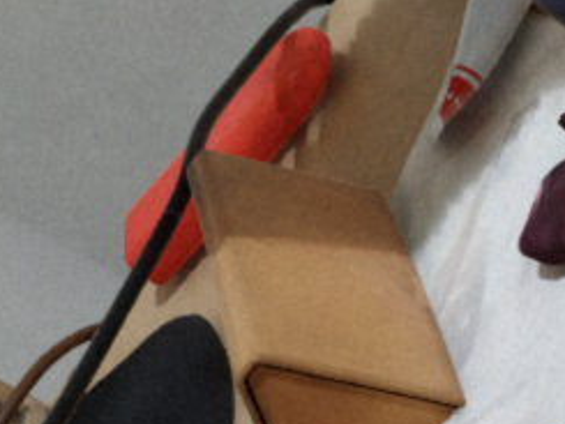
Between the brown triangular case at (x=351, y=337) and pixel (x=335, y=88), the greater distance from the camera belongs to pixel (x=335, y=88).
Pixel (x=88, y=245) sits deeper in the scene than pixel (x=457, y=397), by 1192mm.
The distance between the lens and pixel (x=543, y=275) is 1080mm.
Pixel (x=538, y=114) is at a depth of 1145mm.
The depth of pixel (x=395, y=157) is 1244mm.
